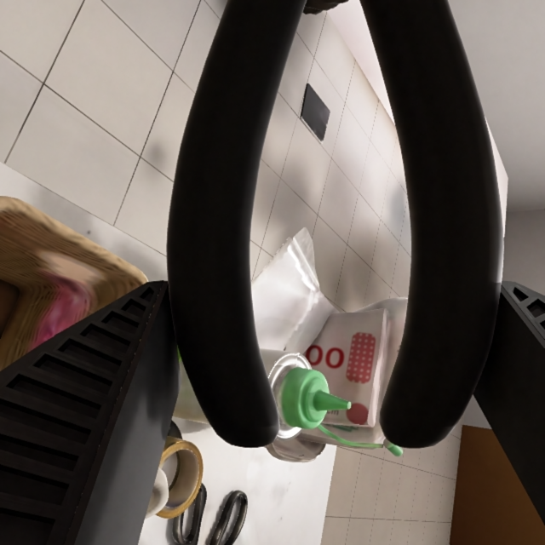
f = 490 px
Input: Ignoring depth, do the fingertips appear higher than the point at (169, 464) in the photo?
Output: Yes.
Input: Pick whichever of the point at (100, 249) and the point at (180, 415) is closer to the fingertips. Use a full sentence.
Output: Comparing the point at (100, 249) with the point at (180, 415), the fingertips are nearer to the point at (100, 249).
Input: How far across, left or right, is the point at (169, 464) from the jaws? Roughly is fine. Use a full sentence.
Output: Laterally, the point at (169, 464) lies away from the gripper tips by 11 centimeters left.
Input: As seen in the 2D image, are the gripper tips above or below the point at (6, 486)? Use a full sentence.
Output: In the 2D image, the gripper tips are above the point at (6, 486).
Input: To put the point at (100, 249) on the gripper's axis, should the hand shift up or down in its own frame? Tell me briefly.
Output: The gripper should go down.
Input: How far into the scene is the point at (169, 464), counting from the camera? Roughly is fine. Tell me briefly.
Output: The point at (169, 464) sits 47 centimeters from the camera.
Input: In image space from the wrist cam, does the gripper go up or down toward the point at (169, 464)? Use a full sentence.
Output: In the camera picture, the jaws need to travel toward the point at (169, 464) by going down.
